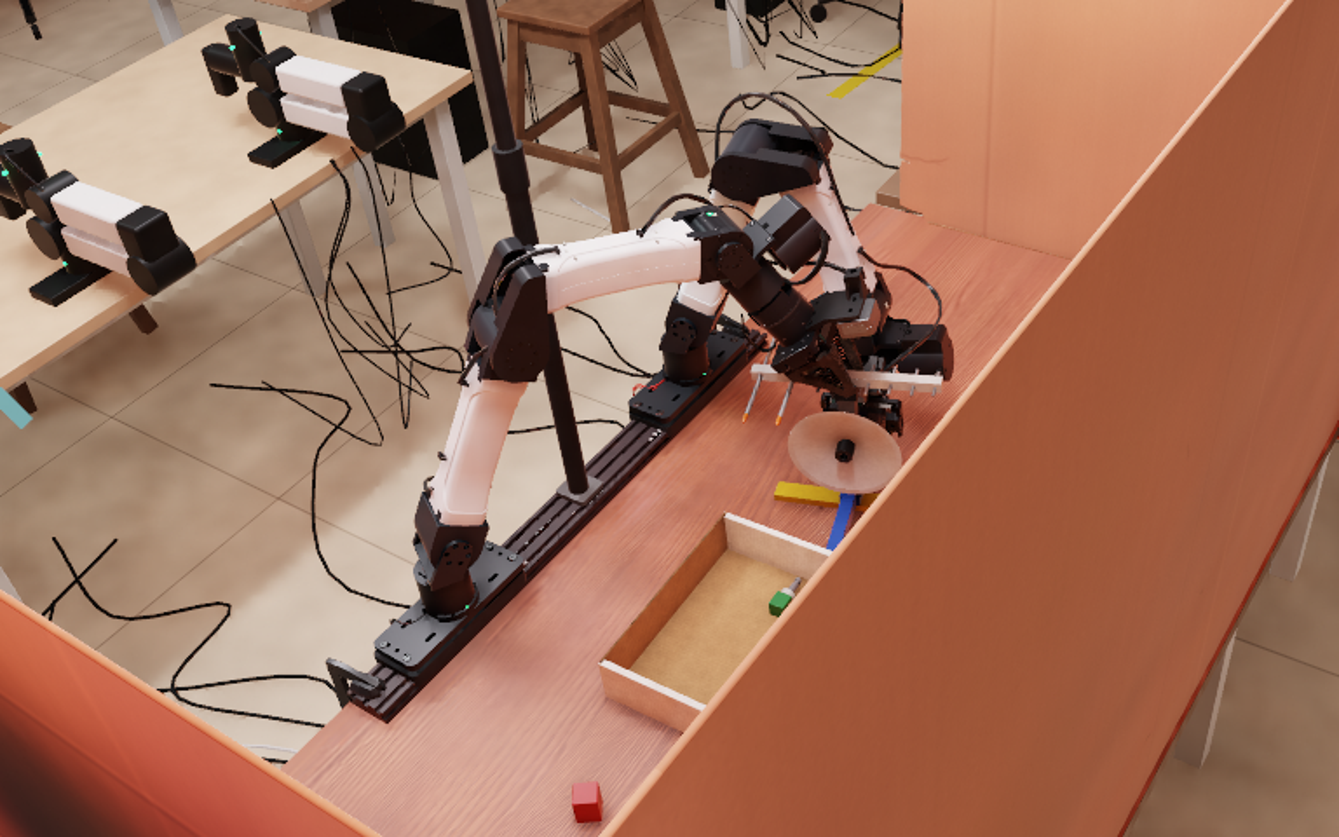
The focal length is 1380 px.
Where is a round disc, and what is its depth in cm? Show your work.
Location: (841, 438)
Edges: (788, 452), (901, 452)
Size in pixels = 901 − 788 = 113 px
Actual size ≈ 14.0 cm
Depth = focal length × actual size / size in pixels = 1380 × 14.0 / 113 = 171.0 cm
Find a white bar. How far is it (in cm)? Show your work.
Location: (883, 381)
Edges: (852, 383), (942, 379)
Size in pixels = √((942 − 852)² + (383 − 379)²) = 90 px
Actual size ≈ 10.4 cm
Depth = focal length × actual size / size in pixels = 1380 × 10.4 / 90 = 159.5 cm
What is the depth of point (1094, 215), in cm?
204.0
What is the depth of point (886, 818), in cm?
68.3
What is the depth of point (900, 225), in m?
2.236
